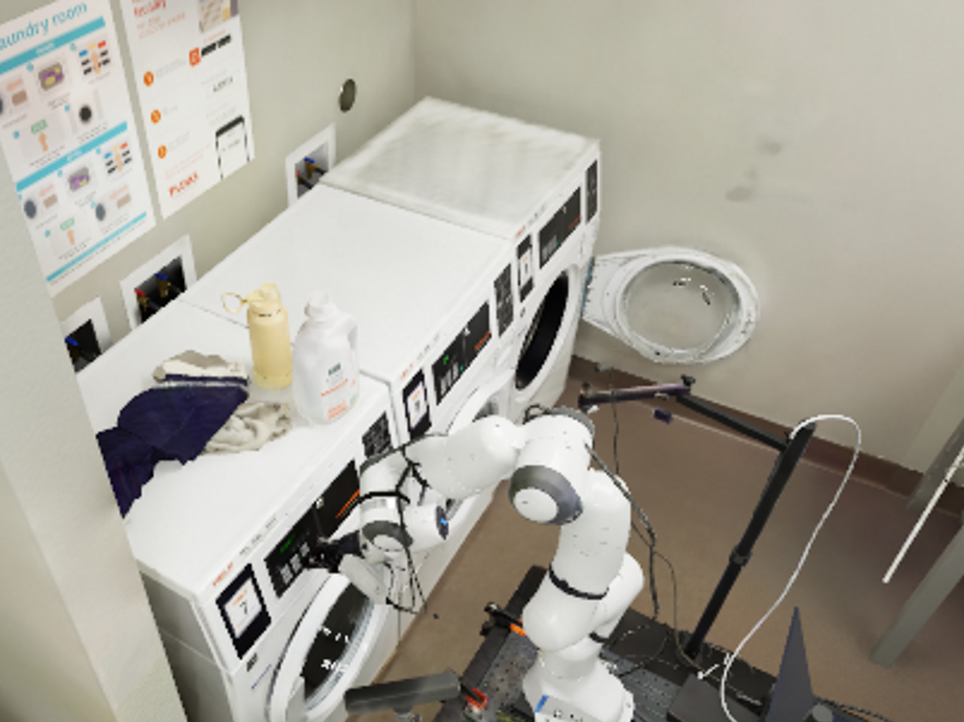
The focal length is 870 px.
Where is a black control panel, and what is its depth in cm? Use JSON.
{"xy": [344, 504], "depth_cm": 197.6}
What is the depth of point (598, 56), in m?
2.820
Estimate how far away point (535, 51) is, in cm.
291.6
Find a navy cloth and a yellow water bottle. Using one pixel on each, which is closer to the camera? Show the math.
Navy cloth: pixel (161, 435), depth: about 174.9 cm
Yellow water bottle: pixel (267, 351), depth: about 192.8 cm
Compare the depths: 174.9 < 192.8
Closer to the camera: navy cloth
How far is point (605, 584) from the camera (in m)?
1.481
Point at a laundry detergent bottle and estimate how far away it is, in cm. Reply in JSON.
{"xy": [332, 337], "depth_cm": 179.7}
